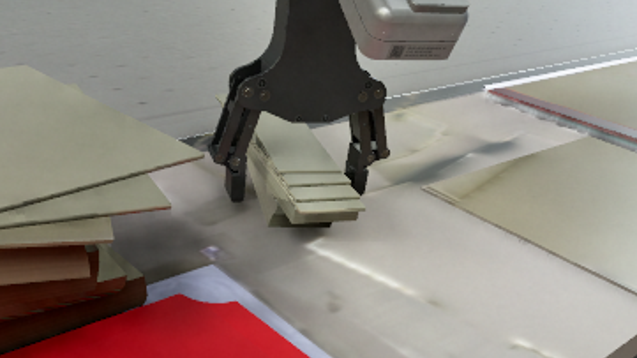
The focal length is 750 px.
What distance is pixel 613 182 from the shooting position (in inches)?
22.81

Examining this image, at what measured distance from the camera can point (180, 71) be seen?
0.706 metres

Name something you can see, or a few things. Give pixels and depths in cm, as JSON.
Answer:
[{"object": "flat beige panel", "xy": [620, 228], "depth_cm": 50.4}]

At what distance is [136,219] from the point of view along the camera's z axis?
1.419 ft

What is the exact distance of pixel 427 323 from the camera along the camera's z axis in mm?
374

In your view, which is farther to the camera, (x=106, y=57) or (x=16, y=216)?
(x=106, y=57)

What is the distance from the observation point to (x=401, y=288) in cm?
40.2

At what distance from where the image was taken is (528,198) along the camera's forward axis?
1.740ft

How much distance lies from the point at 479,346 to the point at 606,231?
178mm

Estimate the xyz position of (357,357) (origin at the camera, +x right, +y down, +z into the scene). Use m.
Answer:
(0.017, 0.081, 0.341)

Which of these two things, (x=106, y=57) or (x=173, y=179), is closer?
(x=173, y=179)

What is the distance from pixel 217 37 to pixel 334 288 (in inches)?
20.21

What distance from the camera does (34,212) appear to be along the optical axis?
272 mm

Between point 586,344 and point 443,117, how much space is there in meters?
0.338

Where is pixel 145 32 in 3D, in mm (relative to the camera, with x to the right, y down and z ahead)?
(-192, -162, 825)

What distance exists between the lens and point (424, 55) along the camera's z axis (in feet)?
1.024

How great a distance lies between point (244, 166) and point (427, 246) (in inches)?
4.67

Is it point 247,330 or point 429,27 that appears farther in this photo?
point 247,330
